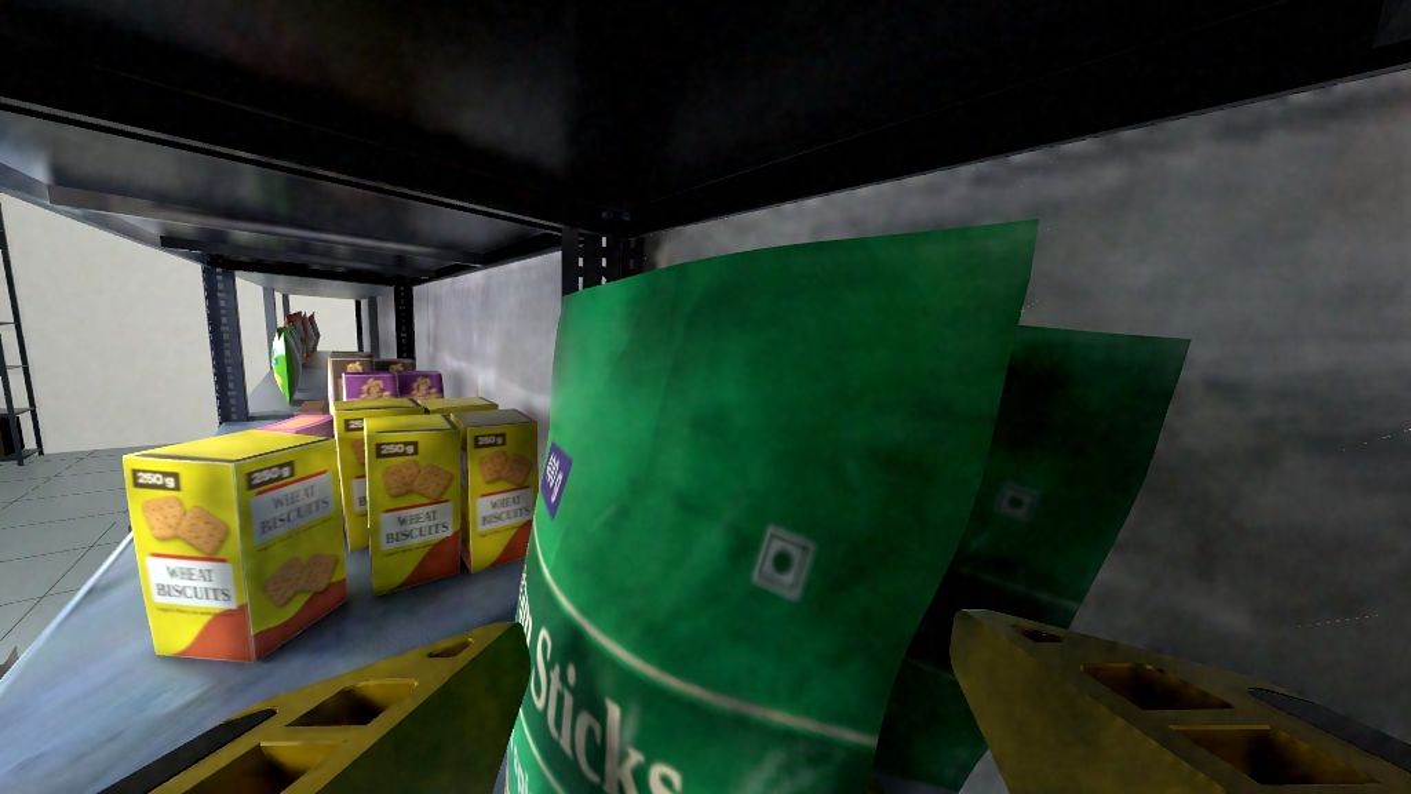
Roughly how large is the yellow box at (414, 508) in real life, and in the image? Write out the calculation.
Physical size ~ 18.1 cm
Endpoints: (411, 415), (418, 584)
Apparent size = sqrt((418 - 411)**2 + (584 - 415)**2) = 169 px
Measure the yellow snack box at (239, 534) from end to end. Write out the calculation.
Physical size ~ 18.6 cm
Endpoints: (227, 434), (256, 662)
Apparent size = sqrt((256 - 227)**2 + (662 - 434)**2) = 230 px
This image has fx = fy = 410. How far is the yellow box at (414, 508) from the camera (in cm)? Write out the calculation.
Depth = focal length * physical size / apparent size = 410 * 18.1 / 169 = 43.9 cm
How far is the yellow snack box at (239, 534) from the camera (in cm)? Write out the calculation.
Depth = focal length * physical size / apparent size = 410 * 18.6 / 230 = 33.2 cm
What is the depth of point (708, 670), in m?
0.075
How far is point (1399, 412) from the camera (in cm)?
12.4
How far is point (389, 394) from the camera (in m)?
0.703
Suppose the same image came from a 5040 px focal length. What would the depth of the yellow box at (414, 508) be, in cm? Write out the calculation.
Depth = focal length * physical size / apparent size = 5040 * 18.1 / 169 = 539.8 cm
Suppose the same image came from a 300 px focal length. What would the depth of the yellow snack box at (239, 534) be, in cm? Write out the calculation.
Depth = focal length * physical size / apparent size = 300 * 18.6 / 230 = 24.3 cm
